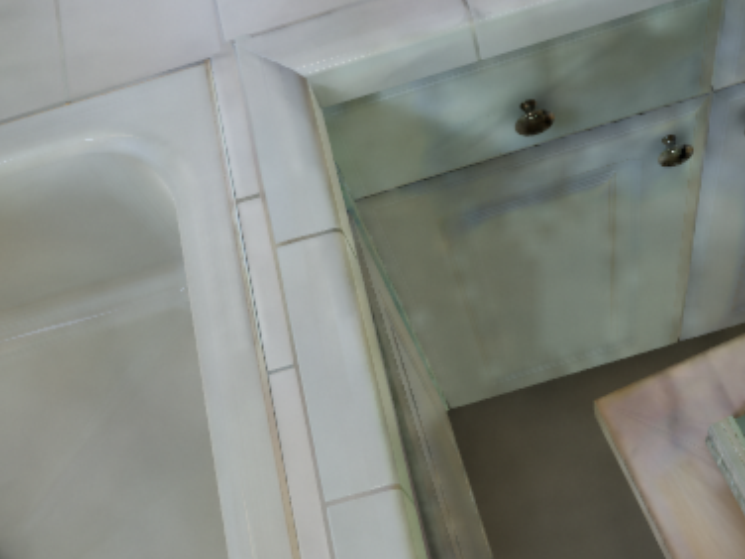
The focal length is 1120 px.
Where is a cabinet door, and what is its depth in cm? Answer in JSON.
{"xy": [528, 236], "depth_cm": 104.6}
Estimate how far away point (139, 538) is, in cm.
80.4
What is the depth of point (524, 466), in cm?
149.1
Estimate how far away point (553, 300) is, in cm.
119.7
